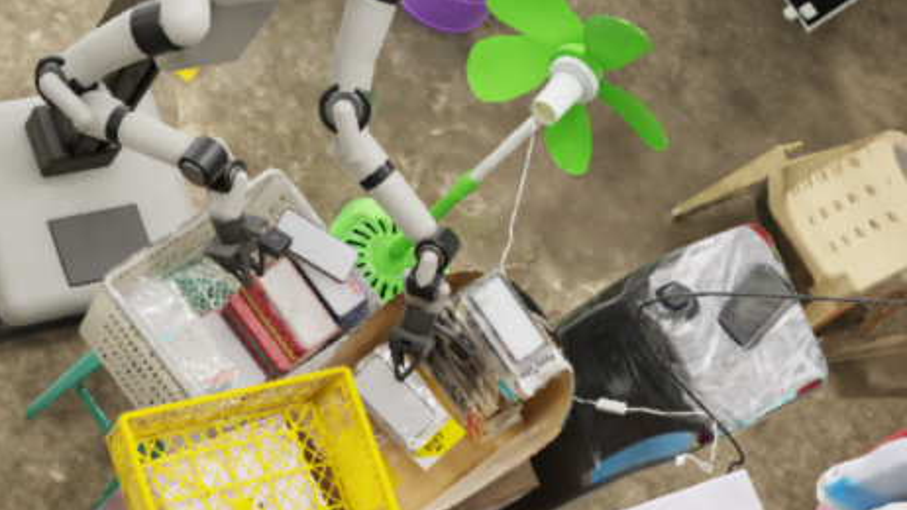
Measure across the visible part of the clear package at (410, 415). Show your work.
Actual size ≈ 21.0 cm
Opposite edges: (361, 365), (445, 451)
Size in pixels = √((445 - 361)² + (451 - 365)²) = 120 px
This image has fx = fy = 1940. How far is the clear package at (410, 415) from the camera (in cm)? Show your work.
Distance = focal length · actual size / size in pixels = 1940 · 21.0 / 120 = 339.5 cm
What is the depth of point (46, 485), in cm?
391.8
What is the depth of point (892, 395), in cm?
481.8
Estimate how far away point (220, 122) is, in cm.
438.7
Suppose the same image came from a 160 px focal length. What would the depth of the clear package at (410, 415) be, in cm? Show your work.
Distance = focal length · actual size / size in pixels = 160 · 21.0 / 120 = 28.0 cm
